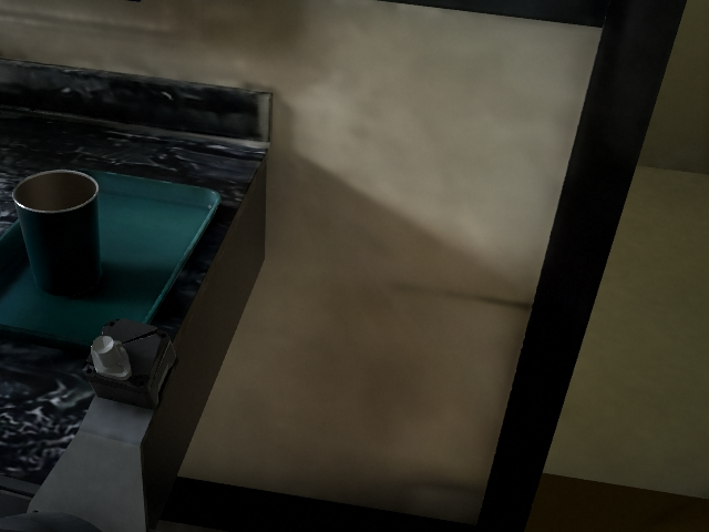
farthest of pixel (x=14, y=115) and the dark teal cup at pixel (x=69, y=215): Pixel (x=14, y=115).
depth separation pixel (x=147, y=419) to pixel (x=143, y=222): 60.3 cm.
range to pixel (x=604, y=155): 105.3 cm.
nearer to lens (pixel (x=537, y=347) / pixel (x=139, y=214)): Pixel (x=139, y=214).
